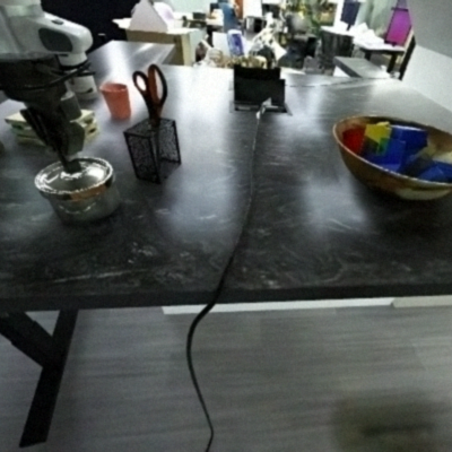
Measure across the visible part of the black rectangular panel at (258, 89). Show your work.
True span ≈ 19.4 cm
Edges: (234, 88), (284, 91)
Span in the image = √((284 − 234)² + (91 − 88)²) = 50 px
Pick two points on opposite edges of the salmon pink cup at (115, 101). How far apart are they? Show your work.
True span ≈ 10.8 cm
Edges: (113, 83), (117, 118)
Span in the image = √((117 − 113)² + (118 − 83)²) = 35 px
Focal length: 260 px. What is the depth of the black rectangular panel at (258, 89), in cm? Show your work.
Distance from the camera = focal length × true span / span in the image = 260 × 19.4 / 50 = 100.9 cm
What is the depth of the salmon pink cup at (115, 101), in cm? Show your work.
Distance from the camera = focal length × true span / span in the image = 260 × 10.8 / 35 = 80.2 cm
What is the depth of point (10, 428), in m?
1.008
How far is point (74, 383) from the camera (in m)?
1.132
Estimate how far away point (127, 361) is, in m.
1.213
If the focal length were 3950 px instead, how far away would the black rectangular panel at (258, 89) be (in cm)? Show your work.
Distance from the camera = focal length × true span / span in the image = 3950 × 19.4 / 50 = 1532.6 cm
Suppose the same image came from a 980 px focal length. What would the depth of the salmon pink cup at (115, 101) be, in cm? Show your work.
Distance from the camera = focal length × true span / span in the image = 980 × 10.8 / 35 = 302.4 cm
